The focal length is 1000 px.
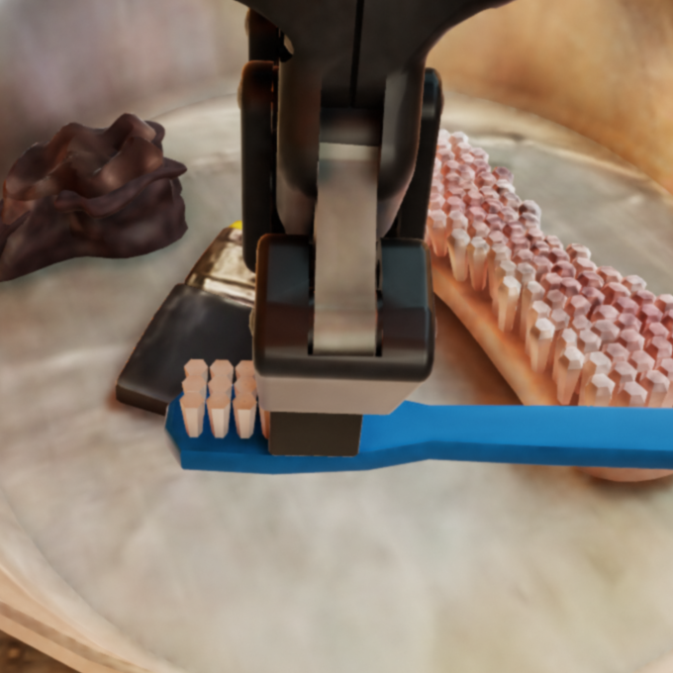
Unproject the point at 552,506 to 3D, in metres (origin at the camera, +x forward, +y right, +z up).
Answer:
(0.316, 0.068, -0.053)

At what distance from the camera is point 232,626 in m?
0.283

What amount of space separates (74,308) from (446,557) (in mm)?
163

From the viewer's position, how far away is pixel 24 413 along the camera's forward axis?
33.1 centimetres

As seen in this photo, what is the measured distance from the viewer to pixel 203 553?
0.978ft

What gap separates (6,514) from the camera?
0.991 ft

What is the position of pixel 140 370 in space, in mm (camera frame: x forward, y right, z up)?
(335, -66, -11)

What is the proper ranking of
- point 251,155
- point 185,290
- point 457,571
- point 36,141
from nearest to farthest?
point 251,155
point 457,571
point 185,290
point 36,141

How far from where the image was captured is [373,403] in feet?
0.587

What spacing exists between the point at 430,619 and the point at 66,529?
111 mm

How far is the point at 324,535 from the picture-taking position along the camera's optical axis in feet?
0.997

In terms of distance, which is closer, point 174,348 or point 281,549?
point 281,549

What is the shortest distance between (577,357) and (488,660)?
0.096 meters

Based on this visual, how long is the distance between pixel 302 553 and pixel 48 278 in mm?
152

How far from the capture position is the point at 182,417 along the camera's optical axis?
10.00 inches

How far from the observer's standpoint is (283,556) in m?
0.298

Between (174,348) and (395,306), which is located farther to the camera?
(174,348)
